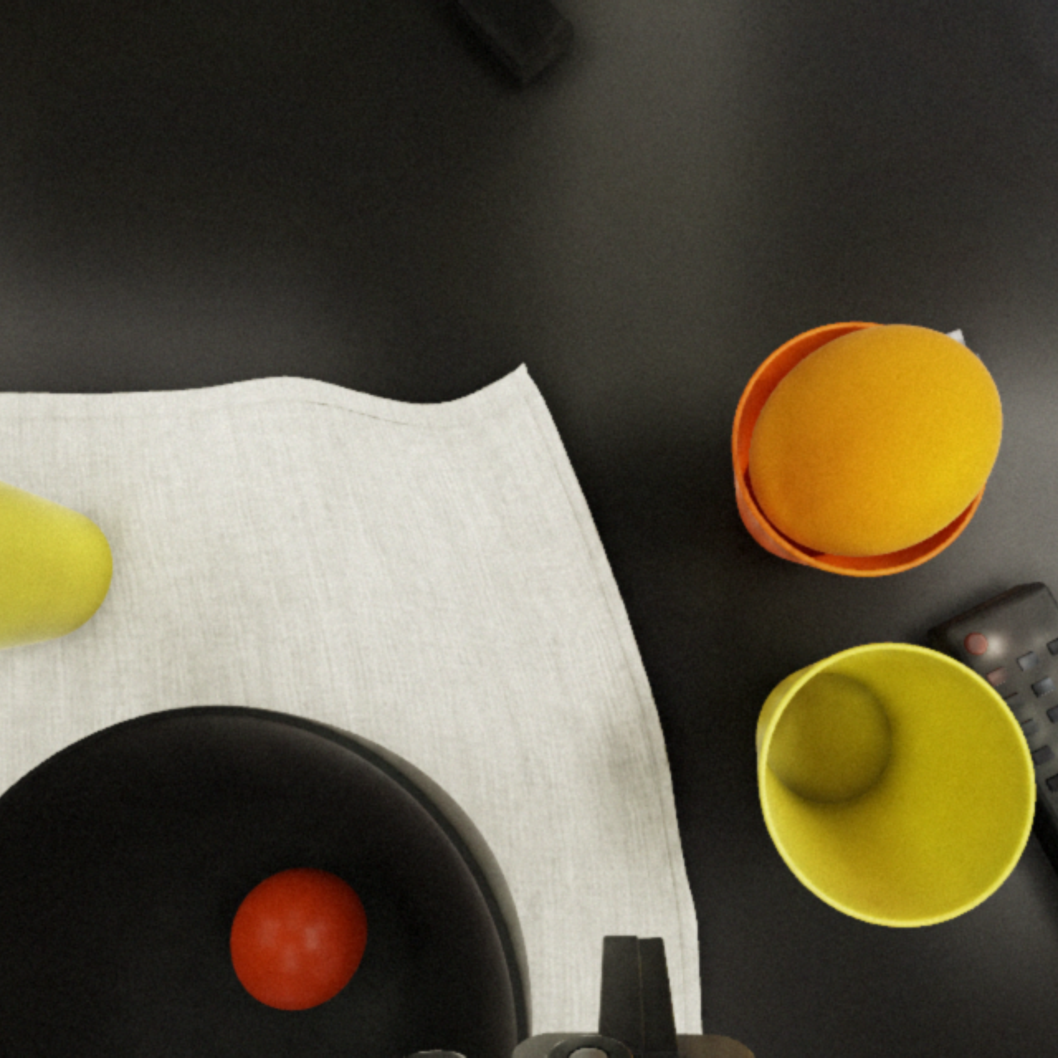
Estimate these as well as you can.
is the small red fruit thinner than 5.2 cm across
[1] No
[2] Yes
2

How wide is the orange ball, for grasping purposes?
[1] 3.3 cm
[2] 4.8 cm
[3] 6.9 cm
3

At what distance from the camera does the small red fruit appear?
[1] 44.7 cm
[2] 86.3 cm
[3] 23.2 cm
3

